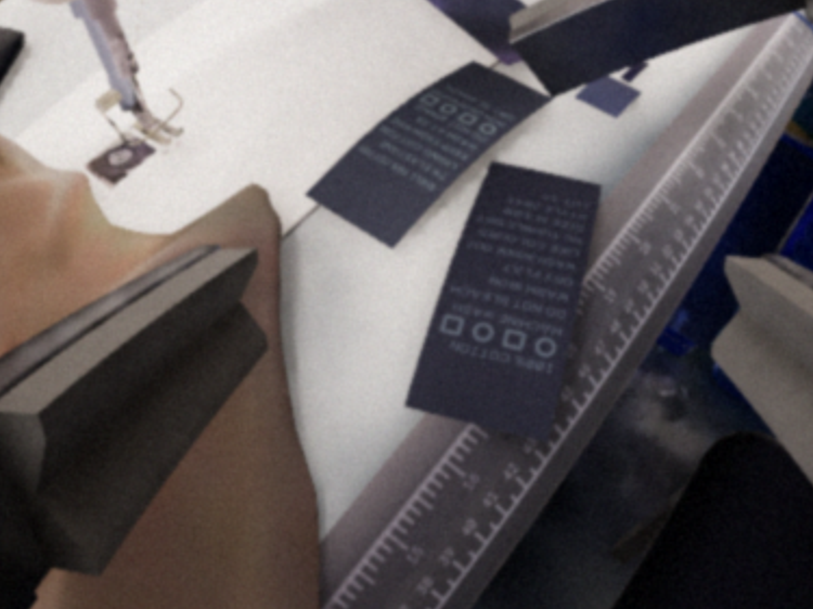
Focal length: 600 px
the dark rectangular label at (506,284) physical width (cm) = 4
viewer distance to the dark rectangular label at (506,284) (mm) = 176
